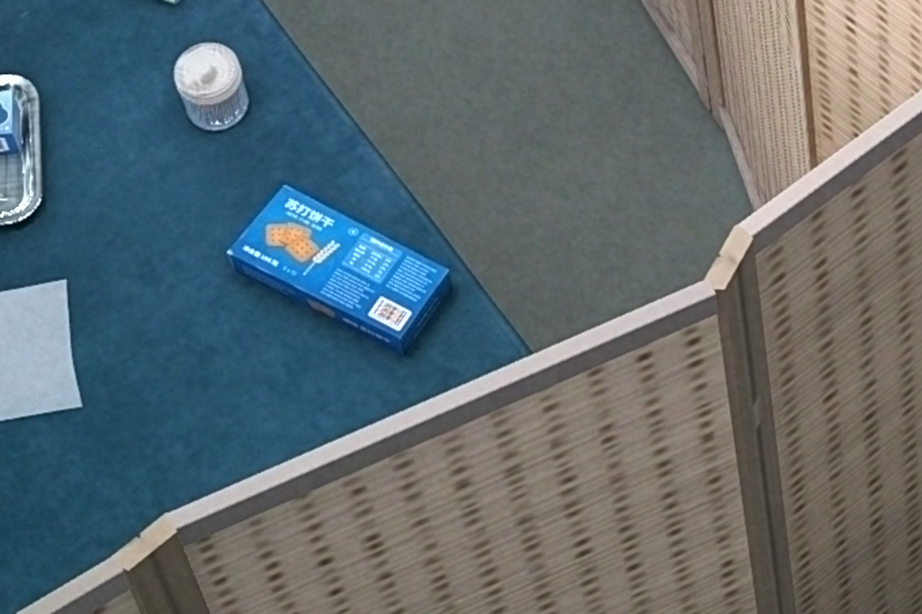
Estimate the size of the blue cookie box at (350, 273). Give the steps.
Real size ≈ 22.5 cm
Edges: (251, 224), (433, 315)
Size in pixels = √((433 - 251)² + (315 - 224)²) = 203 px
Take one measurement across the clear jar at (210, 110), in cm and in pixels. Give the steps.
Real size ≈ 6.9 cm
Edges: (188, 117), (248, 99)
Size in pixels = √((248 - 188)² + (117 - 99)²) = 63 px
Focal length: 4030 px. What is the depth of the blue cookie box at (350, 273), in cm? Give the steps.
Distance = focal length · real size / size in pixels = 4030 · 22.5 / 203 = 446.7 cm
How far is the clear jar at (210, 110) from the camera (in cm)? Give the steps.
Distance = focal length · real size / size in pixels = 4030 · 6.9 / 63 = 441.4 cm
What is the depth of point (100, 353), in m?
4.285
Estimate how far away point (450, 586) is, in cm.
329.9
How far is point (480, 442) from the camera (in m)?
3.128
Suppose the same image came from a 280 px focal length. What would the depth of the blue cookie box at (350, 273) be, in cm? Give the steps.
Distance = focal length · real size / size in pixels = 280 · 22.5 / 203 = 31.0 cm
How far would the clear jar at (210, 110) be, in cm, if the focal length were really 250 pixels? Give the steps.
Distance = focal length · real size / size in pixels = 250 · 6.9 / 63 = 27.4 cm
